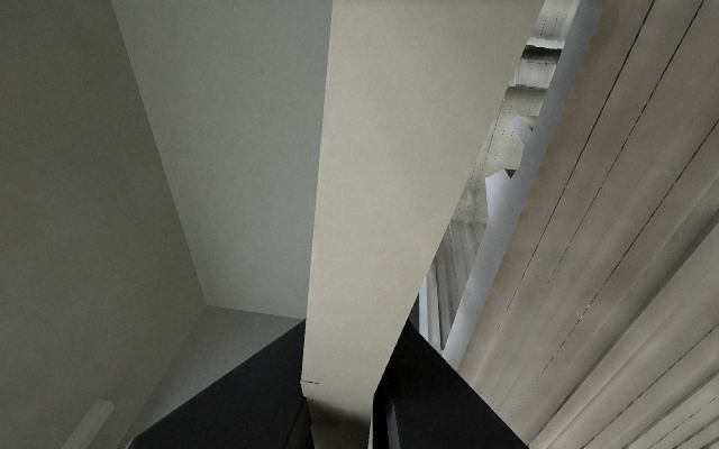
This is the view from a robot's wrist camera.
distance from the spot at (578, 372) to the spot at (493, 285)?
a) 2 cm
b) 4 cm
c) 1 cm
d) 8 cm
d
Guess how far the spot at (537, 244) is from the lens.
a) 13 cm
b) 25 cm
a
I want to know how far the spot at (564, 378) is from the camera.
a) 29 cm
b) 7 cm
c) 11 cm
d) 18 cm
d
Could you estimate how far the spot at (493, 285) is from the camera?
a) 10 cm
b) 15 cm
b
Give me the range from the camera to the spot at (663, 410).
a) 19 cm
b) 9 cm
a
